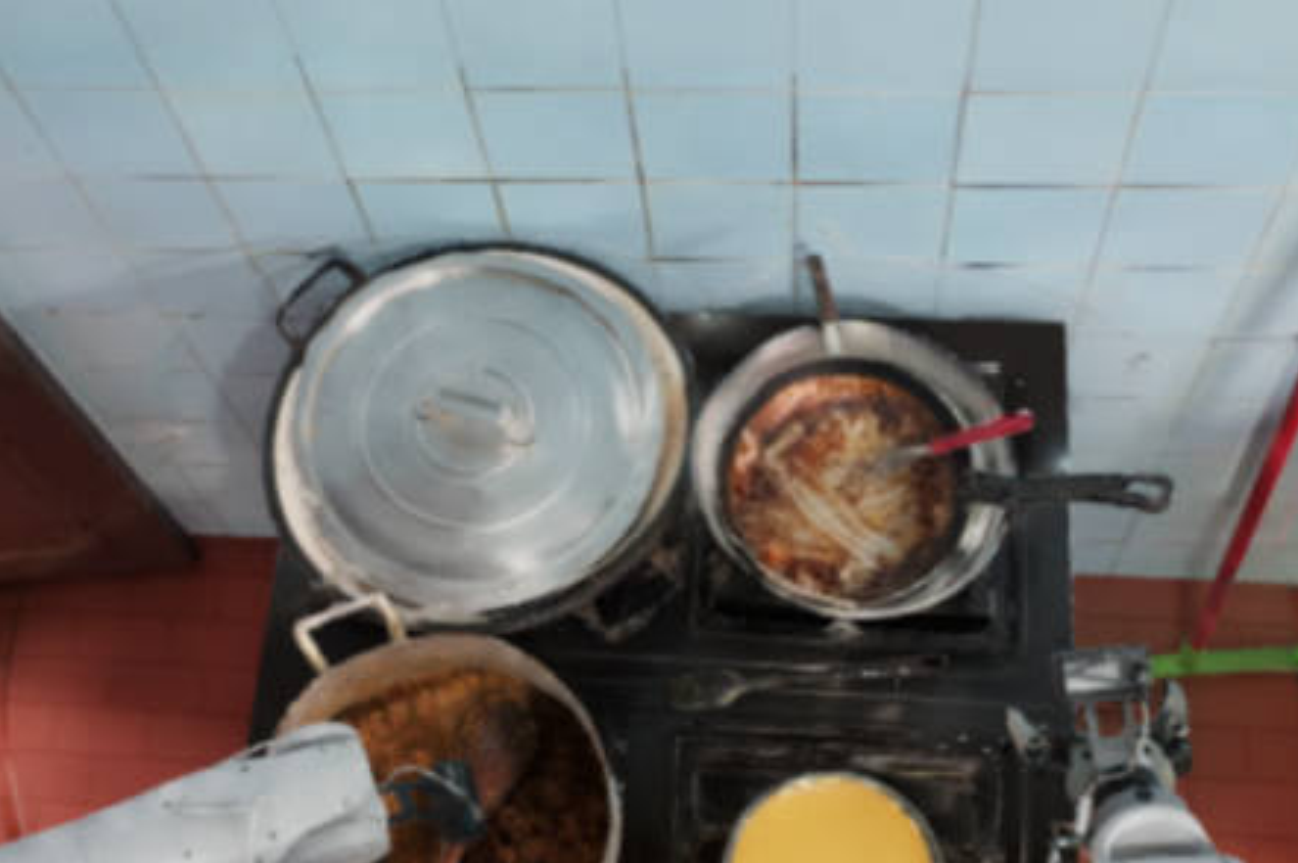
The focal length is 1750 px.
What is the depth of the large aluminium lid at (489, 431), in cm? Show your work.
Actual size ≈ 38.3 cm
Edges: (287, 431), (662, 431)
Apparent size = 662 - 287 = 375 px
Distance from the camera = focal length · actual size / apparent size = 1750 · 38.3 / 375 = 178.7 cm
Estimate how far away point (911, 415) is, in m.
1.660
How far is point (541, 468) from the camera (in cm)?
174.4
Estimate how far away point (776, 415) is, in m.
1.675
